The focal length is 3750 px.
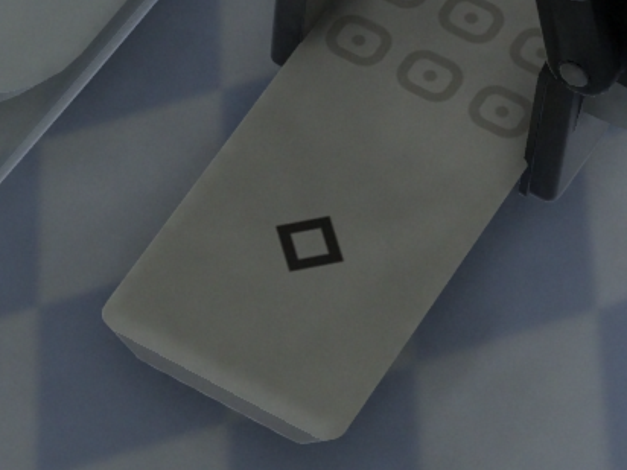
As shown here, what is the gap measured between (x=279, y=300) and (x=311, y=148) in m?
0.030

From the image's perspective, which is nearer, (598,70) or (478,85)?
(598,70)

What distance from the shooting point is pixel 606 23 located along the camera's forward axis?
0.572 m

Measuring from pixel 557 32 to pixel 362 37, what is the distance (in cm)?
5.5

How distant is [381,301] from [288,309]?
0.015 metres

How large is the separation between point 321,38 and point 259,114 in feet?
0.062

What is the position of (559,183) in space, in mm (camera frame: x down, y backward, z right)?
(-8, -616, 40)

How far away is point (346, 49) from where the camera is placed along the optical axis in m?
0.622

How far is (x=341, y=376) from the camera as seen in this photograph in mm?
586

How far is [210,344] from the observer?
58.8cm

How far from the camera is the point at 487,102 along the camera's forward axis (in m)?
0.617

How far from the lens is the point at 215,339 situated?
58.9 centimetres

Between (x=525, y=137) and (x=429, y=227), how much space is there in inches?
0.96

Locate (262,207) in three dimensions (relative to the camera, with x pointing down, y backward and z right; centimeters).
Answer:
(-0.4, -60.3, -0.8)

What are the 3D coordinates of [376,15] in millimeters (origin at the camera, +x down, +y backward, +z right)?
(-37, -626, 11)

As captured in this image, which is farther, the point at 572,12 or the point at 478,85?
the point at 478,85

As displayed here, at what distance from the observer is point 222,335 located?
58.9cm

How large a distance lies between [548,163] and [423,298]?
3.4 cm

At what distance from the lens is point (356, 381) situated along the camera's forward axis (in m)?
0.586

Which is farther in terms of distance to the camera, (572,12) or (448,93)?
(448,93)

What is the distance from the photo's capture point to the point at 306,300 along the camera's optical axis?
1.948 ft
